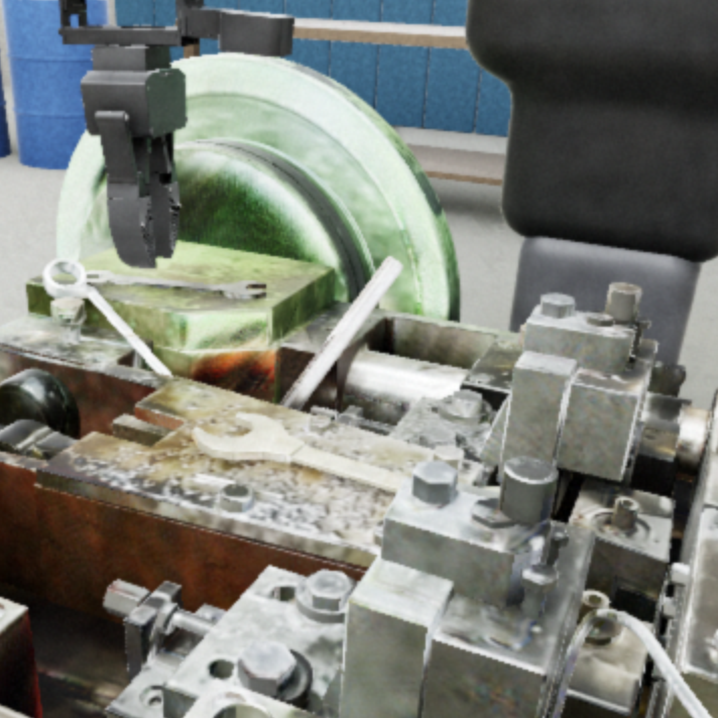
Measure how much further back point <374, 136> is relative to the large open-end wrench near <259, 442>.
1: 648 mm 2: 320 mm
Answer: 2
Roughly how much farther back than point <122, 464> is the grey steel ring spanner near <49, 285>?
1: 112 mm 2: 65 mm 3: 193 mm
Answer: 3
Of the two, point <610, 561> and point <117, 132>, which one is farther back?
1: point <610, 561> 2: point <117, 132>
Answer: 2
